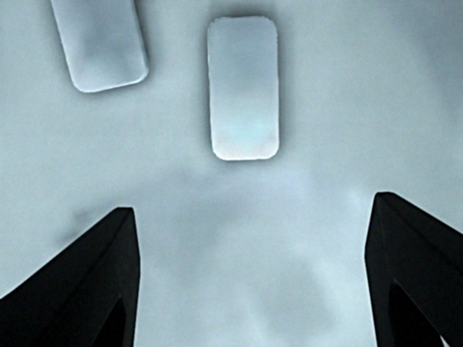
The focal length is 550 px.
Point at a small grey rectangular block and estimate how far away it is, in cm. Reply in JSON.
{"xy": [238, 39], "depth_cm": 13.8}
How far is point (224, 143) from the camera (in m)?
0.142
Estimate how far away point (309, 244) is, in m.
0.153
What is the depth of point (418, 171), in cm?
14.9
